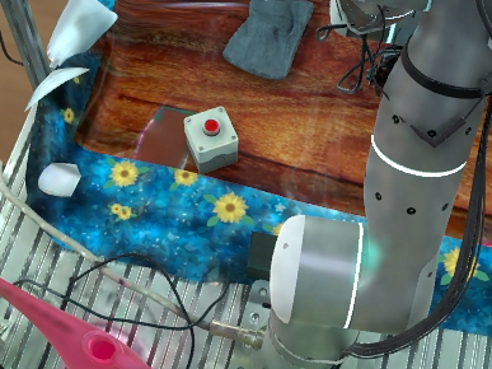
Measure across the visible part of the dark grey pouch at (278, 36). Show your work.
Physical size ≈ 11.2 cm
Opposite edges: (243, 22), (298, 44)
Size in pixels = √((298 - 243)² + (44 - 22)²) = 59 px
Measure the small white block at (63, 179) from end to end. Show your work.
Physical size ≈ 5.9 cm
Opposite edges: (44, 170), (76, 186)
Size in pixels = √((76 - 44)² + (186 - 170)²) = 36 px
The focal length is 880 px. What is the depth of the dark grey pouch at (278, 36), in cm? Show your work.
Depth = focal length × physical size / size in pixels = 880 × 11.2 / 59 = 167.1 cm
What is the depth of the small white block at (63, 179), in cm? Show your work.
Depth = focal length × physical size / size in pixels = 880 × 5.9 / 36 = 144.2 cm
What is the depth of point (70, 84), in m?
1.550
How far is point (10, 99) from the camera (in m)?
2.436
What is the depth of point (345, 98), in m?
1.617
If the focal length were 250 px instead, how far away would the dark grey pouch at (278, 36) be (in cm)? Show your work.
Depth = focal length × physical size / size in pixels = 250 × 11.2 / 59 = 47.5 cm
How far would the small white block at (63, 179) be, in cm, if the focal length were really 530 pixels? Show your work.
Depth = focal length × physical size / size in pixels = 530 × 5.9 / 36 = 86.9 cm
